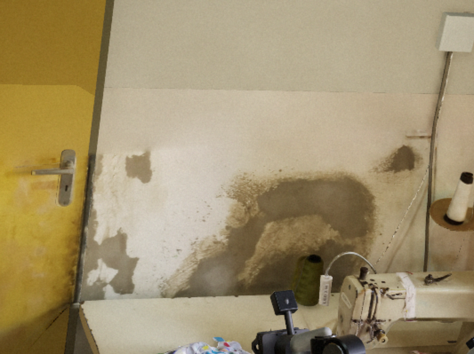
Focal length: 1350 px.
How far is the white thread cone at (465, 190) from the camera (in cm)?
305.1
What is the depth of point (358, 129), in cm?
293.6
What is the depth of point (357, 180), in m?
3.00
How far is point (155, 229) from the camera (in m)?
2.87
